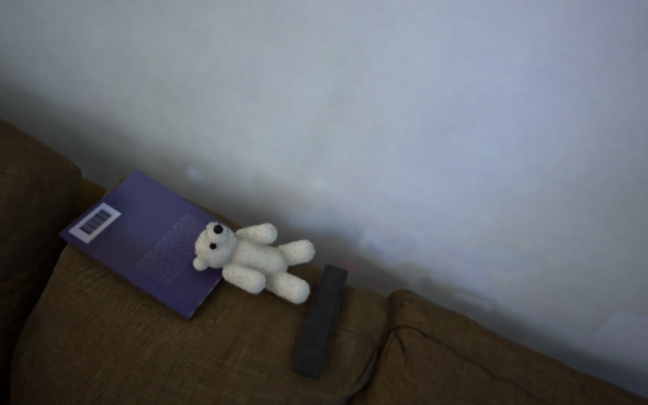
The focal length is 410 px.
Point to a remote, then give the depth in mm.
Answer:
[333,288], 649 mm

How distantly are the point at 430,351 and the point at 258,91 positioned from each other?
0.492m

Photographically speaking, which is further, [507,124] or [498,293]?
[498,293]

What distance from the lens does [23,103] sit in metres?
0.807

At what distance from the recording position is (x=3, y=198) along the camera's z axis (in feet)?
1.906

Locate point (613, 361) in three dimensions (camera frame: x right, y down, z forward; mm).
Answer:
(604, 332, 848)

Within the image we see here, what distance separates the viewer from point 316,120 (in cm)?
66.7

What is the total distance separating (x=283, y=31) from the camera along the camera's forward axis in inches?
23.21

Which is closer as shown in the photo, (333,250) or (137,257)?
(137,257)

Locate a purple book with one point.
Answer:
(129, 240)

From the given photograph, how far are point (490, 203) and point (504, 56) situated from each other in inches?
9.76

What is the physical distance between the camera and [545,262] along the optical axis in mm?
733

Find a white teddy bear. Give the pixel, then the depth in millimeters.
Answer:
(223, 250), 592 millimeters

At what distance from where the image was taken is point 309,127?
0.679 meters

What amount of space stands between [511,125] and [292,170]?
370 mm

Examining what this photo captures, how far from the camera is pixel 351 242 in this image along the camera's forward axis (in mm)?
820

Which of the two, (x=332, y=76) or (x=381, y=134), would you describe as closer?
(x=332, y=76)

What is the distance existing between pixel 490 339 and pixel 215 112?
60.5 centimetres

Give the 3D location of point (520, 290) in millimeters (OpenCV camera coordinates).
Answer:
(381, 170, 789)

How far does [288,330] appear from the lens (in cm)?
60.9
